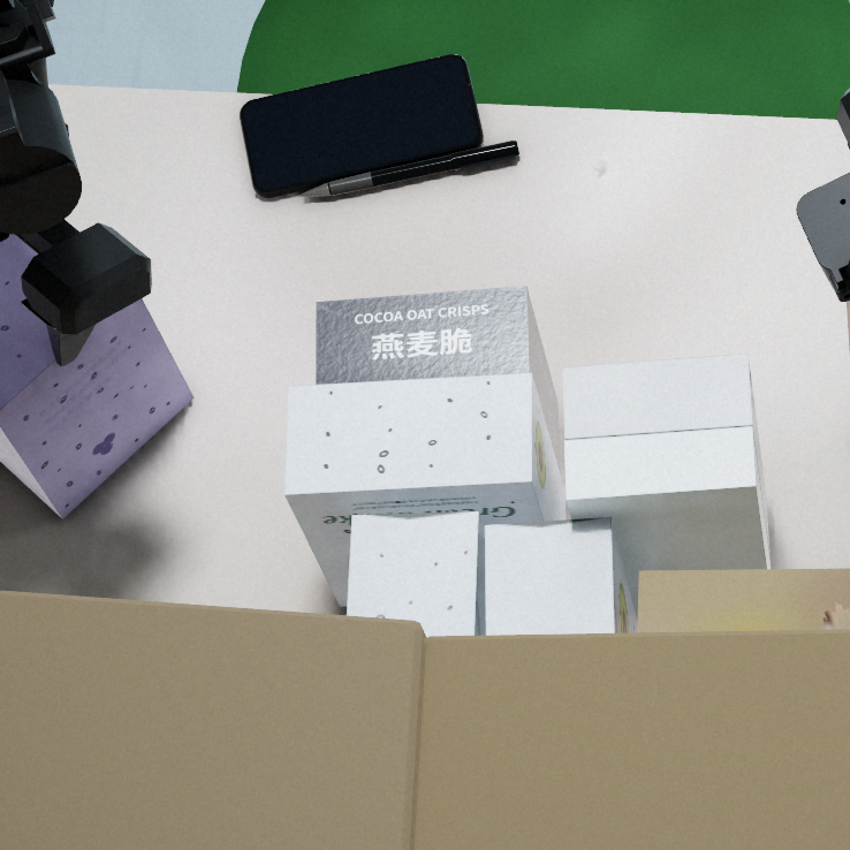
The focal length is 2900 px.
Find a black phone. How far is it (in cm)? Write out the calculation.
Position in the image: (336, 115)
Edge pixels: (246, 152), (475, 99)
Size in the image = sqrt((475 - 246)^2 + (152 - 99)^2) = 235 px
Actual size ≈ 15.0 cm
Depth = focal length * actual size / size in the image = 2900 * 15.0 / 235 = 185.1 cm
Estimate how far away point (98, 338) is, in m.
1.674
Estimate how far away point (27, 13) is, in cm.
153.4
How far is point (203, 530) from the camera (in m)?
1.766
